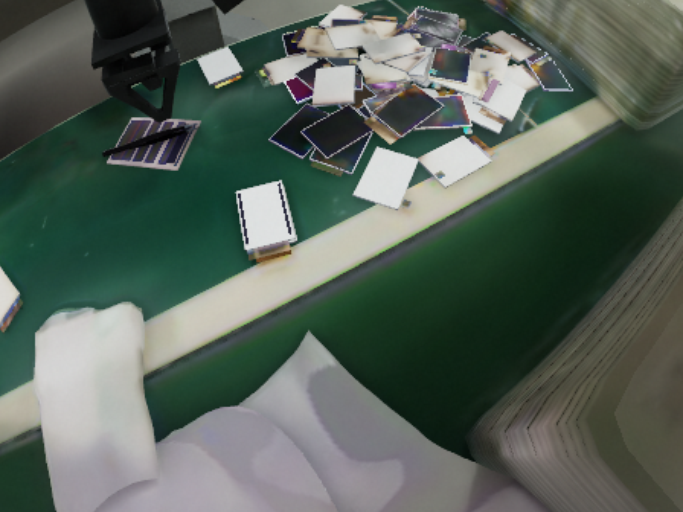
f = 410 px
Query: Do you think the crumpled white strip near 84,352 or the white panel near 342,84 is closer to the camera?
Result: The crumpled white strip.
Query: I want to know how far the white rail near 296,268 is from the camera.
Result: 0.343 m.
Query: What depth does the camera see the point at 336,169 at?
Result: 0.385 m.
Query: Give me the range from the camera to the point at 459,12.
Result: 0.516 m.
